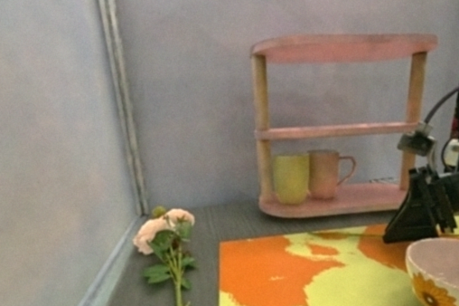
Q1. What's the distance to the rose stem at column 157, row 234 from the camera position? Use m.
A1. roughly 0.455 m

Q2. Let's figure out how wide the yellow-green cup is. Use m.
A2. roughly 0.079 m

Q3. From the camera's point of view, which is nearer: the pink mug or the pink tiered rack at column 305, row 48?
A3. the pink tiered rack

